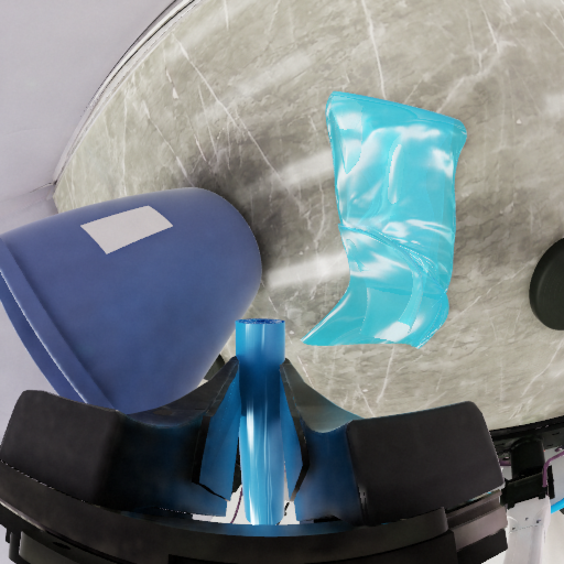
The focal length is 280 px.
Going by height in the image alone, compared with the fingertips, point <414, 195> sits higher.
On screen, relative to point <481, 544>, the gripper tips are higher.
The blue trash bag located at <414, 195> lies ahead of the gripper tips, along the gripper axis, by 14.2 centimetres.
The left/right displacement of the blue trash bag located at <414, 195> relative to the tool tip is 13.6 centimetres right.
